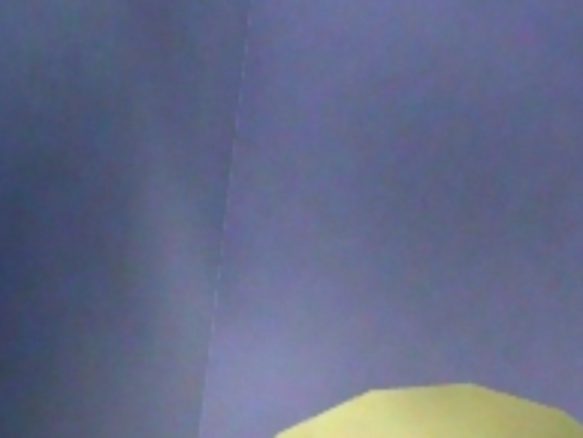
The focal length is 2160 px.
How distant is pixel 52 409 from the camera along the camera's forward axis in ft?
0.284

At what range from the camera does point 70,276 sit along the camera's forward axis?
89 mm

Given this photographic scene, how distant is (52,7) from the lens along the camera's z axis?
8.6 centimetres

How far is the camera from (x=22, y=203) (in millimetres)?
83
